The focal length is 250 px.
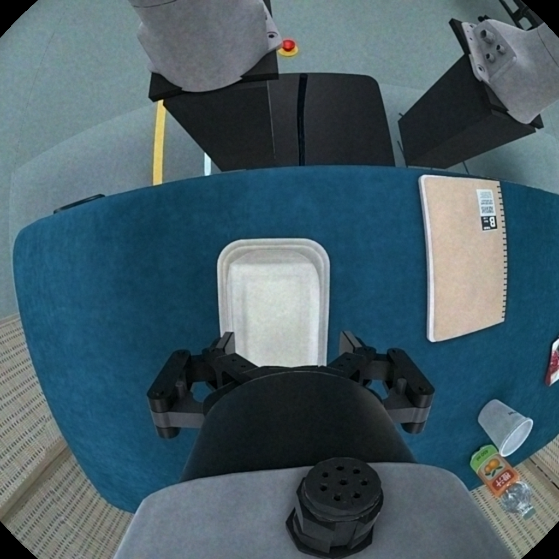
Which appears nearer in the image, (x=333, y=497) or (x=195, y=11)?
(x=333, y=497)

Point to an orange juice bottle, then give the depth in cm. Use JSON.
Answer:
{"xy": [486, 470], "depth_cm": 26.6}

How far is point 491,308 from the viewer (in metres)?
0.276

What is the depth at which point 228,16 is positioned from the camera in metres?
0.147

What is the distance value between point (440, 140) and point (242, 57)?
438mm

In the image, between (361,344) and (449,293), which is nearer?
(361,344)

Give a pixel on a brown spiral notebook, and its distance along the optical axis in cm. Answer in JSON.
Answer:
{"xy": [478, 266], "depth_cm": 26.8}

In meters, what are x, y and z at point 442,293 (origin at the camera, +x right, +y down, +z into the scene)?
(0.206, 0.018, 0.275)

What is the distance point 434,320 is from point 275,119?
0.861 meters

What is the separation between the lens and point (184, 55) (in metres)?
0.183

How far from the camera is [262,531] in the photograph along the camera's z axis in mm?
20

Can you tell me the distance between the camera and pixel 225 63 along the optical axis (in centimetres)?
20.9

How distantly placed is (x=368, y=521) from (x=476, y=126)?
53.9cm

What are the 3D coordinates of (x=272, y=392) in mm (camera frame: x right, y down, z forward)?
(-2, 32, 67)

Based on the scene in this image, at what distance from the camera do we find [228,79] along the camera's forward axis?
0.235 metres

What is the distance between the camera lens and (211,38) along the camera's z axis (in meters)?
0.166

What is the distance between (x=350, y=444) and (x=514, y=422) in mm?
442

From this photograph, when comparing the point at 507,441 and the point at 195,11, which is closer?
the point at 195,11

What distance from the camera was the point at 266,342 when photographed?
243mm
